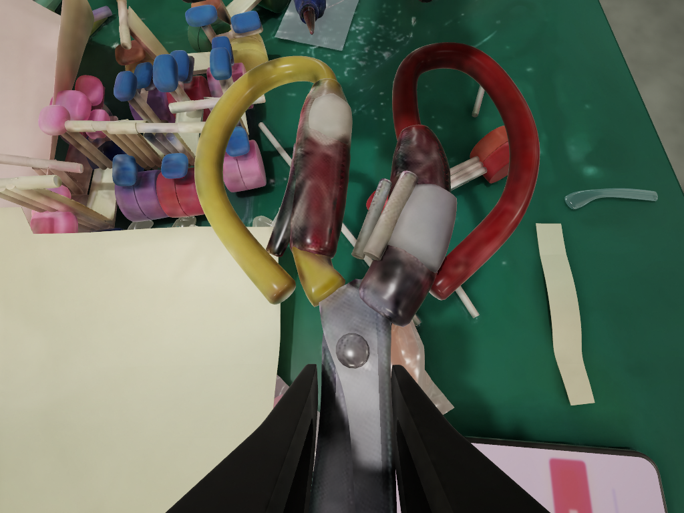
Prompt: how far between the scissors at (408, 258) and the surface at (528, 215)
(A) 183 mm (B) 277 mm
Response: A

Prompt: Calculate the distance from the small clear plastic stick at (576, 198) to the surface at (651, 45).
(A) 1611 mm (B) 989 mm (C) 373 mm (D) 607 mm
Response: A

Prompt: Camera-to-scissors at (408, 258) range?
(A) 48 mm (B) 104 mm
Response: B

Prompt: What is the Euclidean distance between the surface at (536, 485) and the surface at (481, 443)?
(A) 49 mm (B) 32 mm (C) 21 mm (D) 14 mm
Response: B

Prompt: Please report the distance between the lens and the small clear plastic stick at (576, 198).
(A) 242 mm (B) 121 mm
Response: A

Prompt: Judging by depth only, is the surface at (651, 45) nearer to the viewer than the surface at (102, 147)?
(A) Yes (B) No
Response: B

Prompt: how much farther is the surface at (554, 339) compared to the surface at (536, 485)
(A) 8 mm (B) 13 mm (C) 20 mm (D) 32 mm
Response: D

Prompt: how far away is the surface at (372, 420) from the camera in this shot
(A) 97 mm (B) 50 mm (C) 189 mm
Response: A

